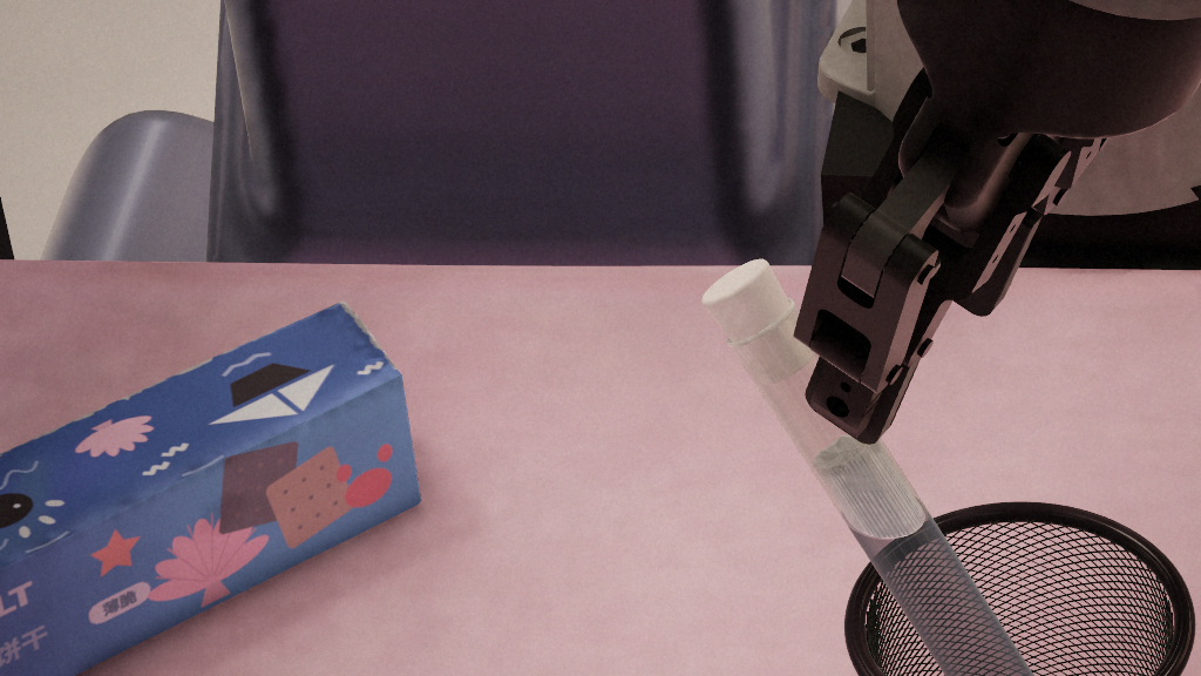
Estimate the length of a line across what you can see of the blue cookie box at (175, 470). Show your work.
True size ≈ 6.9 cm
Edge pixels: (139, 389), (233, 596)
Apparent size = √((233 − 139)² + (596 − 389)²) = 227 px
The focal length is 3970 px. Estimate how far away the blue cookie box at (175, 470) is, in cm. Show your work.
Distance from the camera = focal length × true size / apparent size = 3970 × 6.9 / 227 = 120.7 cm
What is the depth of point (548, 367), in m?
1.281
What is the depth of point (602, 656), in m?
1.175
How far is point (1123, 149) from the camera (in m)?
1.275
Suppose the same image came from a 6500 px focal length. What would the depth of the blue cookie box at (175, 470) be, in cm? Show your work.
Distance from the camera = focal length × true size / apparent size = 6500 × 6.9 / 227 = 197.6 cm
